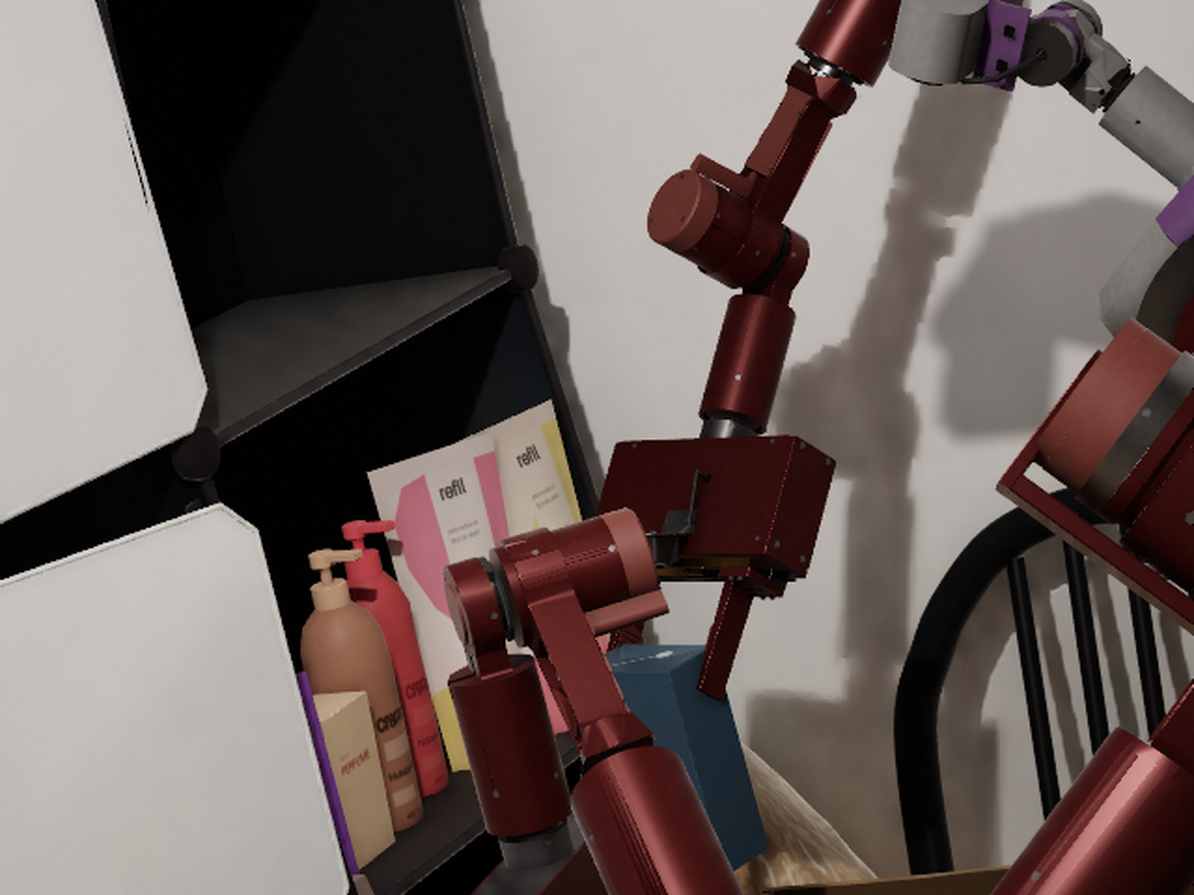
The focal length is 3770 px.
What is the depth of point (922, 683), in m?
2.780
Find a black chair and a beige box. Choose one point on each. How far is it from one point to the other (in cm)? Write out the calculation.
Black chair: at (915, 698), depth ≈ 278.4 cm
Beige box: at (360, 756), depth ≈ 261.5 cm
Difference across the image ≈ 40.0 cm
Depth difference = 278.4 − 261.5 = 16.9 cm
Straight-line distance = √(difference across the image² + depth difference²) = √(40.0² + 16.9²) = 43.4 cm
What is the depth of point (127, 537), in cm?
237.9
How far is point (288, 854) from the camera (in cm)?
246.9
